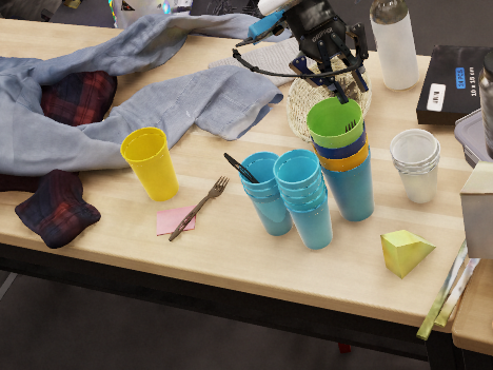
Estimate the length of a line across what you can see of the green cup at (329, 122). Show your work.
Actual span: about 9.5 cm
Endpoints: (306, 122), (363, 122)
Apparent span = 363 - 306 = 57 px
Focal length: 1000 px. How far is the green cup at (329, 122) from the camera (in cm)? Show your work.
Depth = focal length * actual span / apparent span = 1000 * 9.5 / 57 = 166.7 cm
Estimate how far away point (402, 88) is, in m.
1.94
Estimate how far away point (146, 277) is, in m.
1.87
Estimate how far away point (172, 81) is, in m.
2.07
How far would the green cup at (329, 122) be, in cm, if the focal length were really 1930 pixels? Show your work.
Depth = focal length * actual span / apparent span = 1930 * 9.5 / 57 = 321.7 cm
